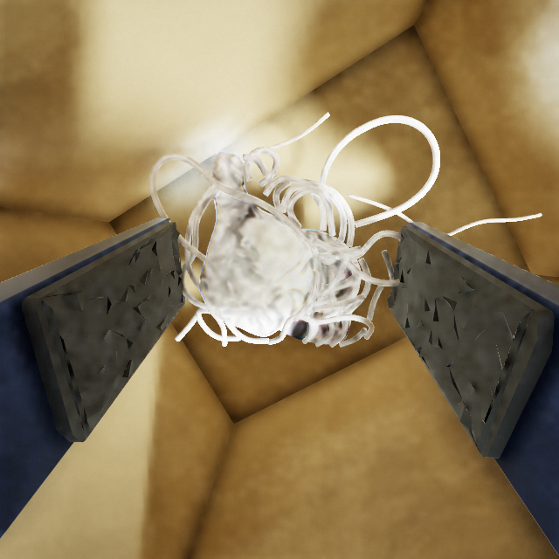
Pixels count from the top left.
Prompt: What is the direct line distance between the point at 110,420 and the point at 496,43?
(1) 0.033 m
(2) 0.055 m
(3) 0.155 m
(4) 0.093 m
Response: 3

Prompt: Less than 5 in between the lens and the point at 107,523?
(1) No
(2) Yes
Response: 2

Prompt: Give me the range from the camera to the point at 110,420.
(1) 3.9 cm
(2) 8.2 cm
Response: 2

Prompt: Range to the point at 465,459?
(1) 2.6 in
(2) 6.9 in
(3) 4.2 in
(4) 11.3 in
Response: 1

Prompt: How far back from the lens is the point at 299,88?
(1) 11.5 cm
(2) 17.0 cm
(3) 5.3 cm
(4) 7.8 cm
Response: 1

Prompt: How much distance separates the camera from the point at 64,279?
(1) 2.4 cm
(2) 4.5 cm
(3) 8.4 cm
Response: 2

